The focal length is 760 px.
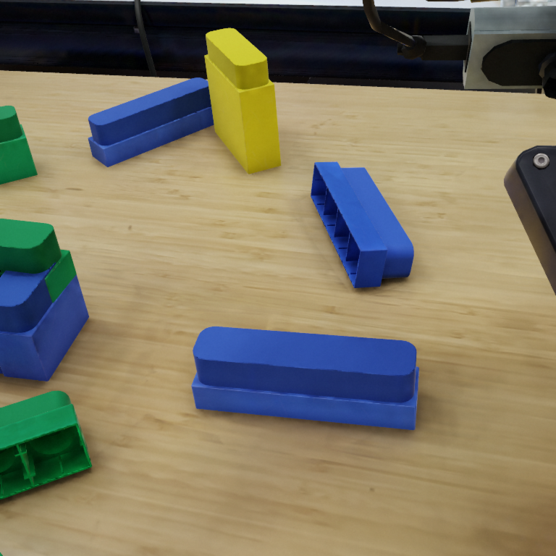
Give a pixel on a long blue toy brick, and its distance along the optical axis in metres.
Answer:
[347,363], 0.405 metres

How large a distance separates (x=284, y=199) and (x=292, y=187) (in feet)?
0.06

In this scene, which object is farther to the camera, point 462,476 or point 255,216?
point 255,216

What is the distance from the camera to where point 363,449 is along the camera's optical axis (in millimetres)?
408

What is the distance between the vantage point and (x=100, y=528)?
1.250ft

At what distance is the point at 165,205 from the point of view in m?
0.62

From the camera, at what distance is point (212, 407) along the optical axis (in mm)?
437

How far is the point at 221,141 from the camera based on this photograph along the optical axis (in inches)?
27.94

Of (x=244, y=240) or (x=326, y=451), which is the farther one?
(x=244, y=240)

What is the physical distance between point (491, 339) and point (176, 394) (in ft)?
0.65

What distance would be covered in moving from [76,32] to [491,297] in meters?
0.73

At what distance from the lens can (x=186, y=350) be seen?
0.48 meters

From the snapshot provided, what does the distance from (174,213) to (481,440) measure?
1.039 feet

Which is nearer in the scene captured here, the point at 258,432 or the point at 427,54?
the point at 427,54

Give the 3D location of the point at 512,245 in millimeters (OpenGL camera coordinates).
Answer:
(169, 23, -544)

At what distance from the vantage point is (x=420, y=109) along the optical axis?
73.0cm

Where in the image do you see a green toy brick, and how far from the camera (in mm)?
[33,251], 451 mm

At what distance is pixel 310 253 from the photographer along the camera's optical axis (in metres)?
0.56

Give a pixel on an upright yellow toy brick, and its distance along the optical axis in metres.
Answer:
[250, 103], 0.619 metres

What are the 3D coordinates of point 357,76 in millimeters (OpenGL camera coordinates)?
(98, 250, -935)
